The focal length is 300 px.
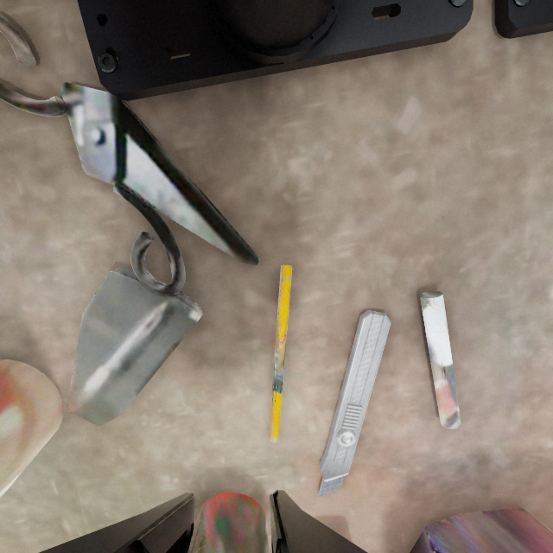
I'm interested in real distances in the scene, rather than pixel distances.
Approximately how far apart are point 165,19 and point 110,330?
184 mm

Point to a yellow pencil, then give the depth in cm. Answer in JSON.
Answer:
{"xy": [281, 348], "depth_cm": 21.3}

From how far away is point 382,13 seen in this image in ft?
0.53

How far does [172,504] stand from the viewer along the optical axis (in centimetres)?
10.9

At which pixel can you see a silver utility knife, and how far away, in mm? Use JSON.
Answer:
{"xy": [351, 394], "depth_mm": 223}

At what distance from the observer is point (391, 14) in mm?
163

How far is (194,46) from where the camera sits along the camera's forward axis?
0.16 metres

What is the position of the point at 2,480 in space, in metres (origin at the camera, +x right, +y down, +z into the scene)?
(-0.157, 0.117, 0.174)

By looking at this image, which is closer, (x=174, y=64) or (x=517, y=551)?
(x=174, y=64)

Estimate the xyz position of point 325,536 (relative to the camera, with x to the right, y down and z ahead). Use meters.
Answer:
(0.013, 0.067, 0.078)

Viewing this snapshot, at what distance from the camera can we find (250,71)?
0.536 feet

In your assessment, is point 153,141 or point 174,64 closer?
point 174,64

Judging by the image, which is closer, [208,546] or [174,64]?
[174,64]

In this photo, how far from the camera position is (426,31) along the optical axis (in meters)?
0.16

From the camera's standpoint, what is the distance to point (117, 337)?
8.06 inches

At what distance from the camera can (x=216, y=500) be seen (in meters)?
0.24

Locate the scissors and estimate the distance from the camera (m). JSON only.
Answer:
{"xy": [147, 186], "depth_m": 0.186}

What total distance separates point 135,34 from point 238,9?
65 millimetres

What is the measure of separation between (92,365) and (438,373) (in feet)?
0.80

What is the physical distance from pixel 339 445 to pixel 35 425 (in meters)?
0.21
